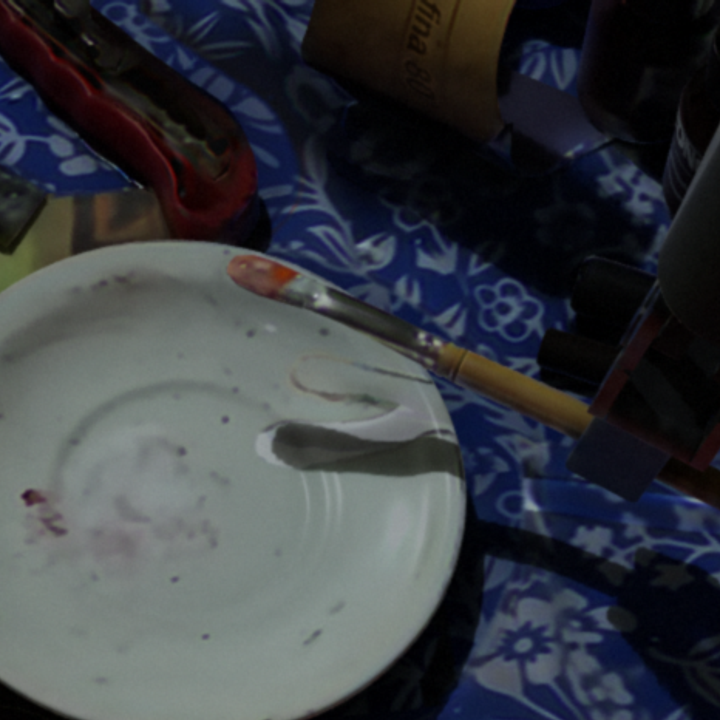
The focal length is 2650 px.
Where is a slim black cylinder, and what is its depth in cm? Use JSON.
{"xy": [558, 346], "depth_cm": 76.4}
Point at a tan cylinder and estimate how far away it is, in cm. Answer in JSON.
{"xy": [394, 51], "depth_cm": 75.9}
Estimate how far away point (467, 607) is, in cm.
72.7
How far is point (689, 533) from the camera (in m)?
0.749
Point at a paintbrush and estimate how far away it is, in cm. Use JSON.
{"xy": [550, 413], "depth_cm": 70.5}
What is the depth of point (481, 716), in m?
0.710
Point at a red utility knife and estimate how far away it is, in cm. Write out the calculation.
Position in the image: (121, 87)
Endpoints: (81, 140), (162, 61)
Size in the image = sqrt((162 - 81)**2 + (140 - 61)**2) = 113 px
Physical size ~ 3.4 cm
Distance = focal length * physical size / size in the image = 2650 * 3.4 / 113 = 79.7 cm
